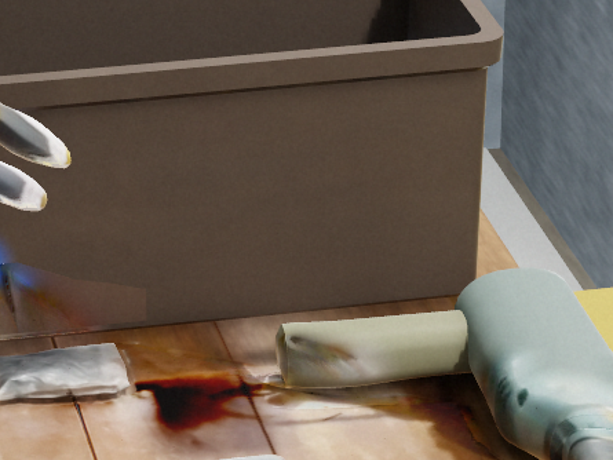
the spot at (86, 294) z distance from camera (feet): 7
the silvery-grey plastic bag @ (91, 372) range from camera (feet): 7
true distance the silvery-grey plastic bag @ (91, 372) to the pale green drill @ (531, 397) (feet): 1
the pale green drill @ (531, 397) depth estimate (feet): 7
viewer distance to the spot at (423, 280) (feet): 8
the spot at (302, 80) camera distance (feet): 7
